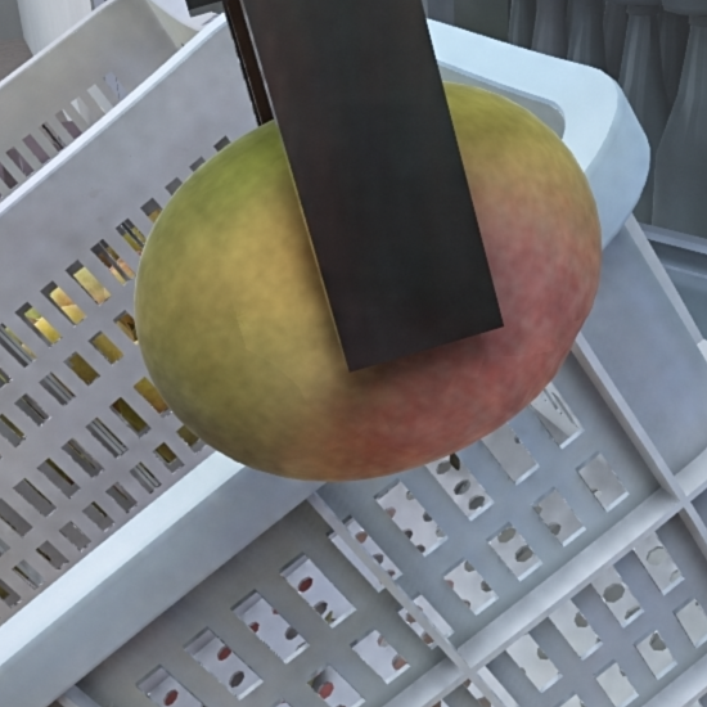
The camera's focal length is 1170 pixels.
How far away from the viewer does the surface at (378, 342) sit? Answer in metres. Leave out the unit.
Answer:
0.116
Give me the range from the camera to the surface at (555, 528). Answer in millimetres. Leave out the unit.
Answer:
706
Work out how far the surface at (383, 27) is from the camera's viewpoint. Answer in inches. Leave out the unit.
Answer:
4.4
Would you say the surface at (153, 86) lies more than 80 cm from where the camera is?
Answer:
No
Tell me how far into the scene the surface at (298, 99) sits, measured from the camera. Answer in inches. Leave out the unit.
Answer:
4.4
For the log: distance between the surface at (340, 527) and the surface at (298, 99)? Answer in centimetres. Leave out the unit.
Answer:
20.5
